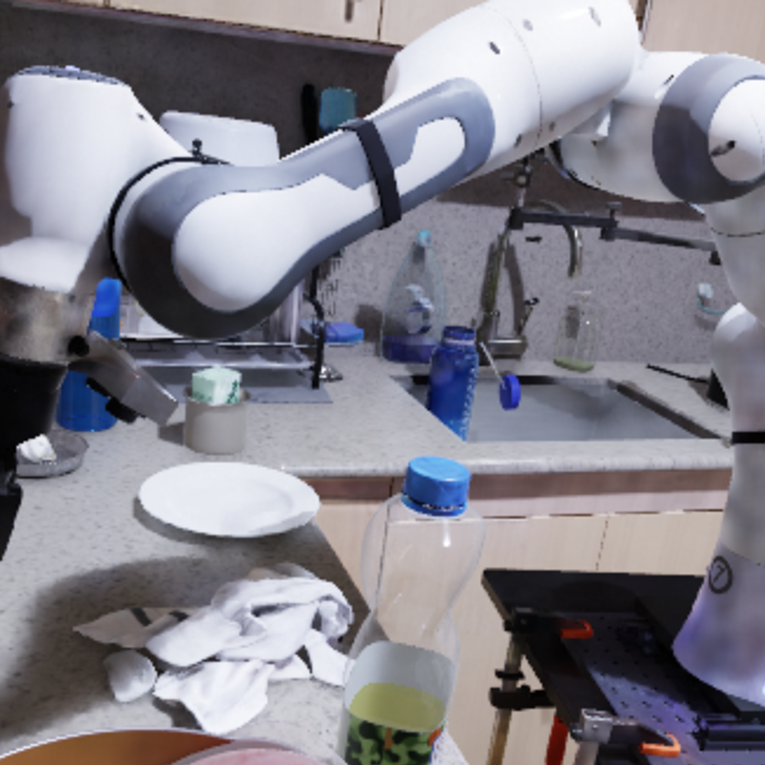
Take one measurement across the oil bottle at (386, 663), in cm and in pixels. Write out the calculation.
True size ≈ 7.3 cm
Edge pixels: (347, 656), (457, 678)
Size in pixels = sqrt((457 - 347)^2 + (678 - 656)^2) = 112 px
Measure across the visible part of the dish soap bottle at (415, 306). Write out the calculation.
True size ≈ 27.0 cm
Edge pixels: (408, 363), (425, 230)
Size in pixels = sqrt((425 - 408)^2 + (363 - 230)^2) = 134 px
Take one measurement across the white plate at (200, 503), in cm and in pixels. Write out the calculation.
True size ≈ 22.0 cm
Edge pixels: (141, 499), (319, 499)
Size in pixels = 319 - 141 = 178 px
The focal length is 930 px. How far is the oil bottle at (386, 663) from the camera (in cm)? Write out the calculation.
Distance = focal length * true size / size in pixels = 930 * 7.3 / 112 = 60.6 cm
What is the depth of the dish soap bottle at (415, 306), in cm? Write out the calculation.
Distance = focal length * true size / size in pixels = 930 * 27.0 / 134 = 187.4 cm
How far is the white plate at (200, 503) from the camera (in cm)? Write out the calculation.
Distance = focal length * true size / size in pixels = 930 * 22.0 / 178 = 114.9 cm
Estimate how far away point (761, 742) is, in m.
0.923
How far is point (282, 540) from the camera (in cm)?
109.6
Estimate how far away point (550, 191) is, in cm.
195.5
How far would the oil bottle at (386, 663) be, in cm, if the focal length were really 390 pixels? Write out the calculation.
Distance = focal length * true size / size in pixels = 390 * 7.3 / 112 = 25.4 cm
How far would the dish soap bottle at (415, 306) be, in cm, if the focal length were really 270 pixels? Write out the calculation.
Distance = focal length * true size / size in pixels = 270 * 27.0 / 134 = 54.4 cm
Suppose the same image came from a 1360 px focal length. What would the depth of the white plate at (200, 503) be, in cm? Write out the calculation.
Distance = focal length * true size / size in pixels = 1360 * 22.0 / 178 = 168.1 cm
